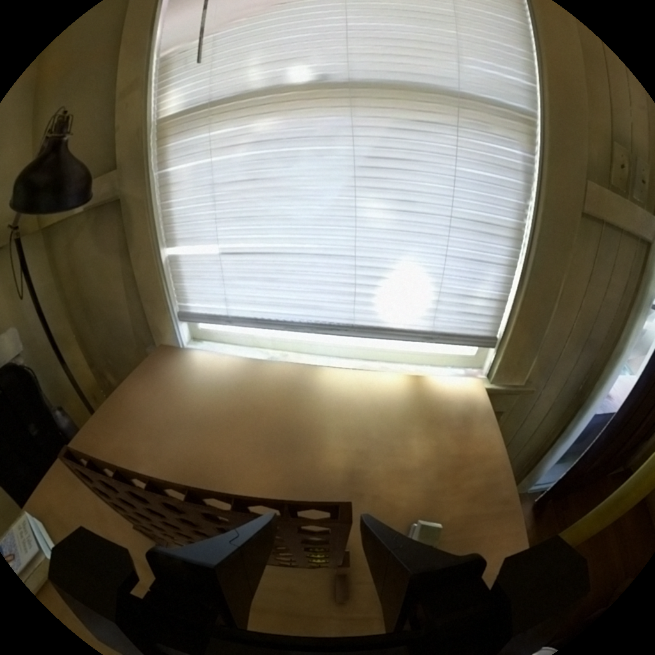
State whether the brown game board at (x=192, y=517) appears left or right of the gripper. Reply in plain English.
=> Measured against the claw, the brown game board at (x=192, y=517) lies left.
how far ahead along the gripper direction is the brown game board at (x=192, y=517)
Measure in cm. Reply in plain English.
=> The fingertips would draw even with the brown game board at (x=192, y=517) after a forward move of 2.7cm.
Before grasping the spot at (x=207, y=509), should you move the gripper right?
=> No
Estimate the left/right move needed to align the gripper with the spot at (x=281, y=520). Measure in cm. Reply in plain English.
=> Taken left-right from the claw, the spot at (x=281, y=520) is located 2.3cm to the left.
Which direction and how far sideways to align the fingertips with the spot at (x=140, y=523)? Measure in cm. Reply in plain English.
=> The left/right gap between the gripper fingers and the spot at (x=140, y=523) measures 21.0cm to the left.
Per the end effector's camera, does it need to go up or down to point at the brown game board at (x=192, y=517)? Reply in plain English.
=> Judging by the wrist camera, the tool tip reaches alignment with the brown game board at (x=192, y=517) by moving down.
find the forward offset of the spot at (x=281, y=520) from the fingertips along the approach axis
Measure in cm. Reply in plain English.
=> Ignoring sideways offset, the spot at (x=281, y=520) is ahead of the fingertips along the approach axis by 1.1cm.
